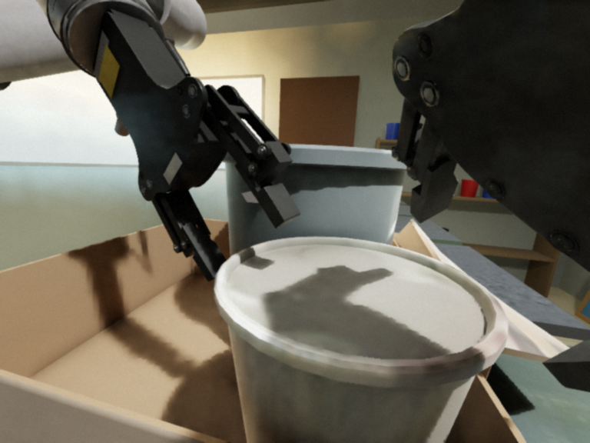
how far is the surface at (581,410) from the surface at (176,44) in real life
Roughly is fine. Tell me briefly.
They're about 66 cm apart.
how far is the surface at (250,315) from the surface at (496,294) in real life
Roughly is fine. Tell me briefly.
They're about 51 cm apart.
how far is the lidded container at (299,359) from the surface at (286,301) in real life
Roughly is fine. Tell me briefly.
They're about 3 cm apart.
